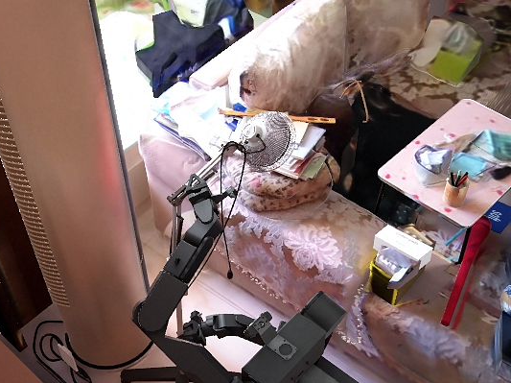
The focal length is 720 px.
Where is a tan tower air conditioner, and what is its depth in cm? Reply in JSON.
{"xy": [45, 123], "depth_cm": 198.5}
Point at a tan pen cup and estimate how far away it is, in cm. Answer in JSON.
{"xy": [452, 187], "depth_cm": 242.8}
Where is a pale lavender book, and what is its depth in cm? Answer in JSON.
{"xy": [305, 148], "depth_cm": 269.7}
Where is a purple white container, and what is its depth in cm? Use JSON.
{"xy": [435, 159], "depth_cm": 256.5}
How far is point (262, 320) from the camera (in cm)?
214.0
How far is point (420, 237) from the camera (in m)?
2.501
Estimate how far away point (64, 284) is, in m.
2.538
